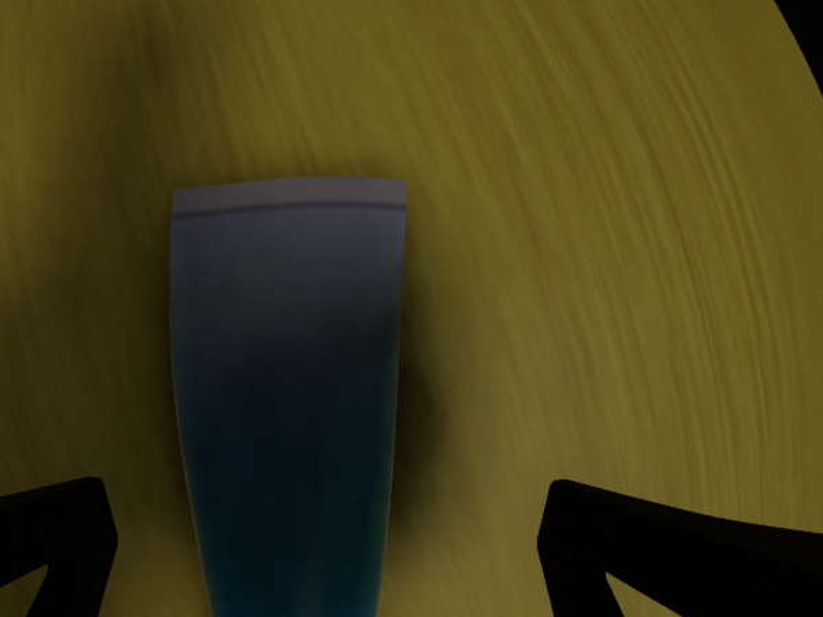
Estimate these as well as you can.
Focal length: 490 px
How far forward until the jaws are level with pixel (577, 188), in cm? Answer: Looks like 5.3 centimetres.
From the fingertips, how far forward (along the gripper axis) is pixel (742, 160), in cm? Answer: Around 5.7 centimetres to go.
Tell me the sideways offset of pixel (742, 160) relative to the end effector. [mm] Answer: That's 130 millimetres to the right.
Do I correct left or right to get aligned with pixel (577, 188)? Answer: For pixel (577, 188), it's right.
